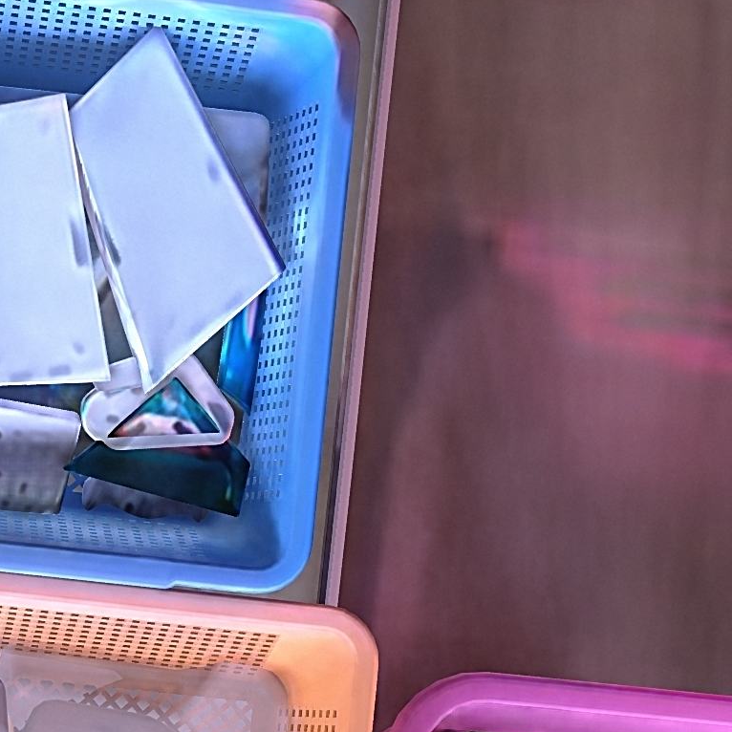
1. Depth to the spot at (6, 129), please.
1.78 m
2. How far away does the spot at (200, 231) sit from the point where this was shot?
1.80 m
3. What's the distance to the spot at (212, 627) from the camera position?
1.76 m
4. The white box @ (165, 268) and the spot at (200, 231): distance?
0.03 m
